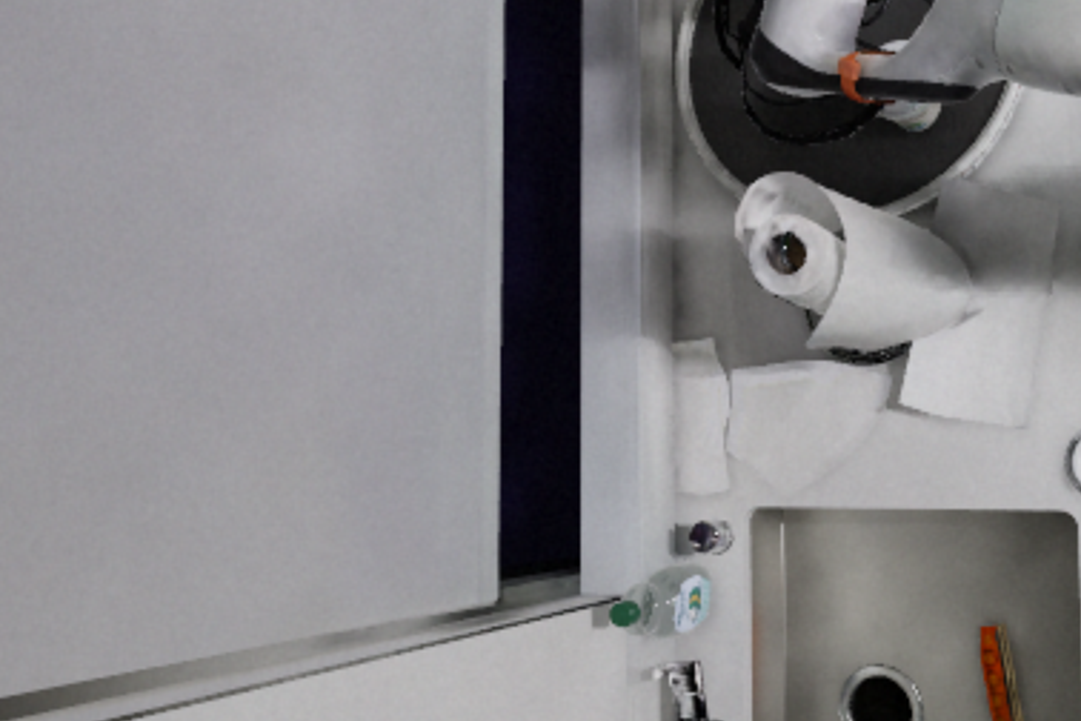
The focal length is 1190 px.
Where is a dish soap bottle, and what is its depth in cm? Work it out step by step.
Location: (676, 605)
Endpoints: (666, 567), (666, 637)
Apparent size = 637 − 567 = 70 px
Real size ≈ 8.3 cm
Distance from the camera = focal length × real size ÷ apparent size = 1190 × 8.3 ÷ 70 = 141.1 cm
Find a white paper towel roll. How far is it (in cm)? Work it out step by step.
Location: (867, 284)
Endpoints: (813, 348), (873, 209)
Apparent size = √((873 − 813)² + (348 − 209)²) = 151 px
Real size ≈ 16.3 cm
Distance from the camera = focal length × real size ÷ apparent size = 1190 × 16.3 ÷ 151 = 128.5 cm
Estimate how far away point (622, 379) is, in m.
1.502
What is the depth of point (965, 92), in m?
1.019
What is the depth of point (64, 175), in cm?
82.1
